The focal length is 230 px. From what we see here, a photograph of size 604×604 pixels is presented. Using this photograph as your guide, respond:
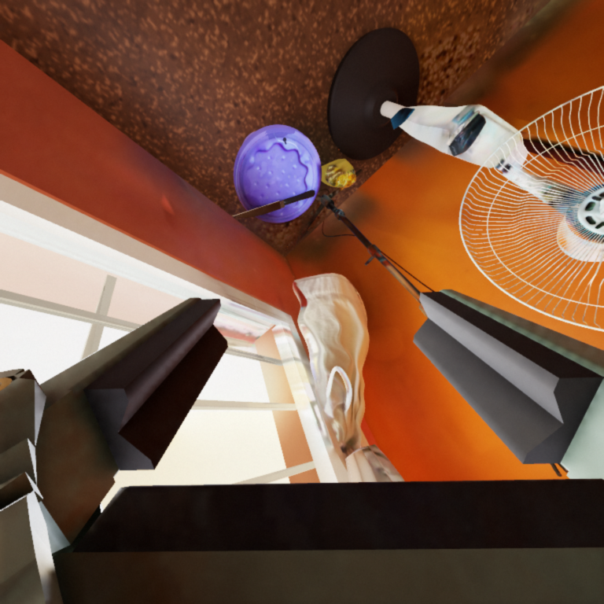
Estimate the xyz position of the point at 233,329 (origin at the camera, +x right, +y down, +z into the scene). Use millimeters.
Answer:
(-178, 72, 585)

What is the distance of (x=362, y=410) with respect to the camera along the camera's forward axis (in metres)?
0.510

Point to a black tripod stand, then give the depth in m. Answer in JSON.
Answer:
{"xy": [393, 270], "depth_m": 0.519}

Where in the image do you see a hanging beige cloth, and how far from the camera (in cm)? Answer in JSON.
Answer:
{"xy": [322, 322], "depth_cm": 54.9}

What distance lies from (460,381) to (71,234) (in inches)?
16.60

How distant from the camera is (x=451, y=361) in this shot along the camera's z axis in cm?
7.0

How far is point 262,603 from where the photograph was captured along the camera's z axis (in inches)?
0.64

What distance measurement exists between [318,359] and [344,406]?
4.36 inches

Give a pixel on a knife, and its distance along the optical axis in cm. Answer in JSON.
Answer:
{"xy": [295, 199], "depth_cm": 61.9}

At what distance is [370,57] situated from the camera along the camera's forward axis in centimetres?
61.3

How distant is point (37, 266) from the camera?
32.9 centimetres

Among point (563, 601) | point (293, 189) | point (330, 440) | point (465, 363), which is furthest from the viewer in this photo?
point (293, 189)

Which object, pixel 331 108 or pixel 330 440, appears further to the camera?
pixel 331 108

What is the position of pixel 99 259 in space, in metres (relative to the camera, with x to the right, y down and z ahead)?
(-0.301, -0.064, 0.335)

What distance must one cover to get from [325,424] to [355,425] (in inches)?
3.09

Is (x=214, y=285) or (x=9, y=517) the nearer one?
(x=9, y=517)

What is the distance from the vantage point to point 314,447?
1.347 ft

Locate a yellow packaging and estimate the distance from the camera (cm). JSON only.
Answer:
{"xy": [335, 169], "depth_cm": 72.4}

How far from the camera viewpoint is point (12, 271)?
1.061 ft

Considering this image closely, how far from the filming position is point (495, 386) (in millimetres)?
56

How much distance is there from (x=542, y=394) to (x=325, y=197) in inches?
32.35
